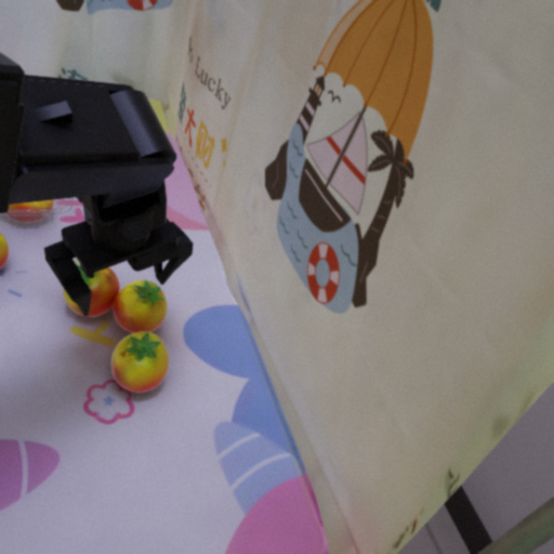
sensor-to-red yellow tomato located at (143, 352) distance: 655 millimeters
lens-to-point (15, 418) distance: 620 millimeters
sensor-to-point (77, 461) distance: 603 millimeters
